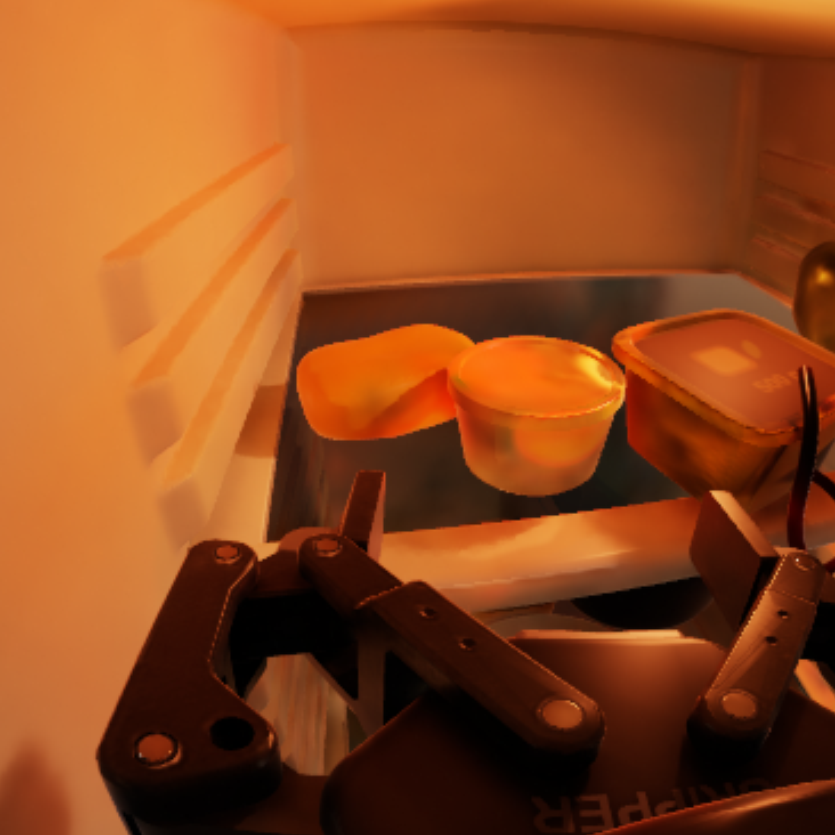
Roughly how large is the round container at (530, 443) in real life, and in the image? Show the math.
Physical span ≈ 6.8 cm
Edges: (456, 415), (613, 415)
Span in pixels = 613 − 456 = 157 px
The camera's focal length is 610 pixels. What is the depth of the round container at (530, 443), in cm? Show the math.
Depth = focal length × physical span / span in pixels = 610 × 6.8 / 157 = 26.4 cm
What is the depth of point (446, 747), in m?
0.071
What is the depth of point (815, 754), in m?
0.066
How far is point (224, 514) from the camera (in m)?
0.261
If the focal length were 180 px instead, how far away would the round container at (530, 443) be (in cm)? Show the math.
Depth = focal length × physical span / span in pixels = 180 × 6.8 / 157 = 7.8 cm
